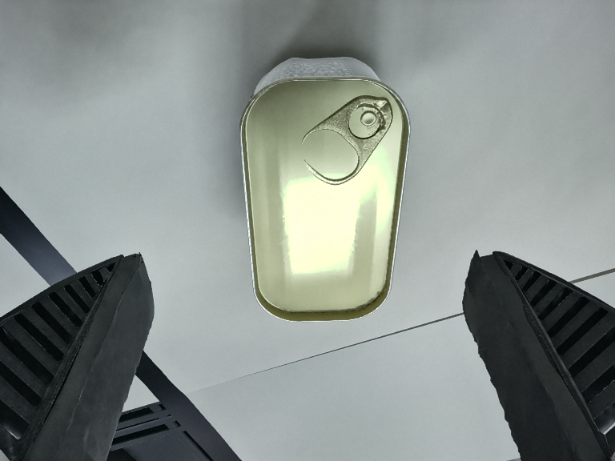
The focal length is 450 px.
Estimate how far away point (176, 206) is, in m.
0.215
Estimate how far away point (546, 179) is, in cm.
21.3
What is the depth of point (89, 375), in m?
0.094
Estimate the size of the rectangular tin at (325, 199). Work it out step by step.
Real span ≈ 10.5 cm
Edge pixels: (323, 58), (327, 321)
Span in pixels = √((327 − 323)² + (321 − 58)²) = 263 px
